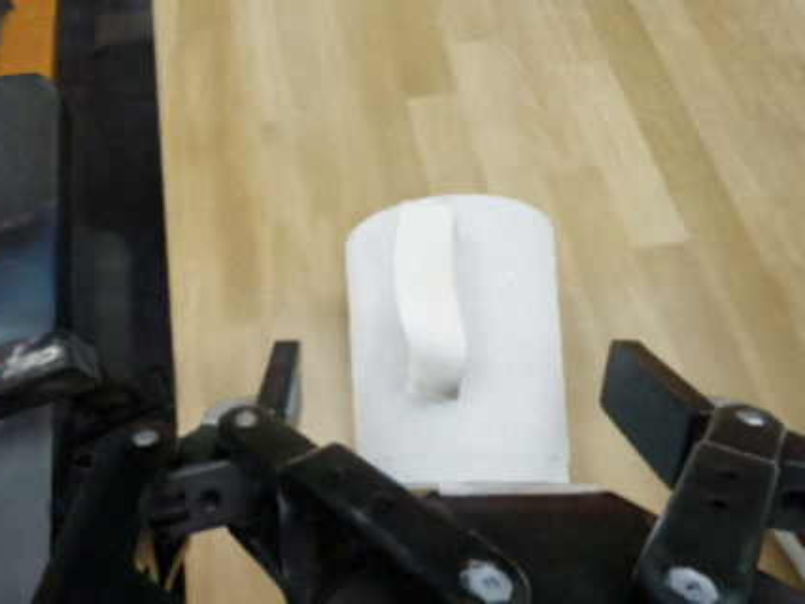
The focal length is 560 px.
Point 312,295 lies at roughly 236 mm from the camera.
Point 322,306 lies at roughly 234 mm from the camera.
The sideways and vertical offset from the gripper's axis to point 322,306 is 39 mm left and 11 mm down.
